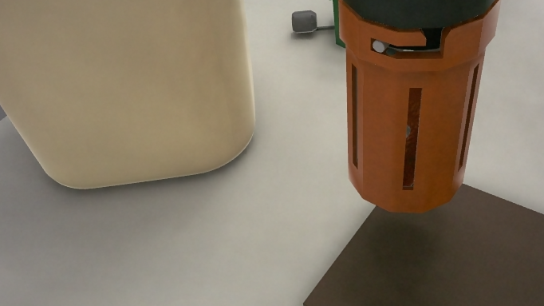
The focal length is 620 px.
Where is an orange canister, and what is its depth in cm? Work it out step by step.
Pixel: (381, 117)
Edge pixels: (347, 93), (476, 105)
Apparent size = √((476 − 347)² + (105 − 93)²) = 130 px
Physical size ≈ 6.7 cm
Distance from the camera = focal length × physical size / apparent size = 620 × 6.7 / 130 = 32.0 cm
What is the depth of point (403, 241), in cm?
41.0
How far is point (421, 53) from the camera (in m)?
0.283
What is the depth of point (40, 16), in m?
0.379
